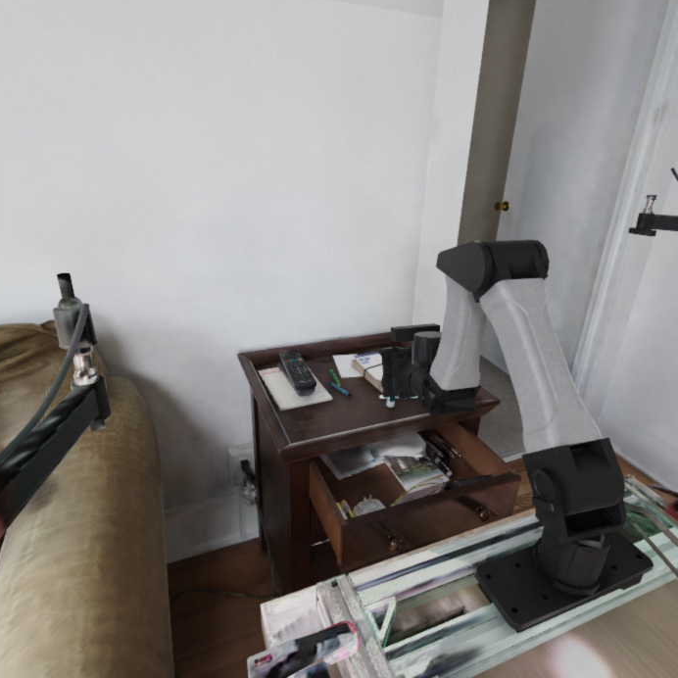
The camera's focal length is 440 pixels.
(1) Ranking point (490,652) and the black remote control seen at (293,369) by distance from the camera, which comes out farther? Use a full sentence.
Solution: Between point (490,652) and the black remote control seen at (293,369), the more distant from the lens is the black remote control seen at (293,369).
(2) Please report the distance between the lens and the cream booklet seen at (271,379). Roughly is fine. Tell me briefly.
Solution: The depth of the cream booklet seen at (271,379) is 43in.
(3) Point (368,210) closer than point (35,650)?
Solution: Nope.
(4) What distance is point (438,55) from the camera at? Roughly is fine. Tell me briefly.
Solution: The camera is separated from point (438,55) by 43in.
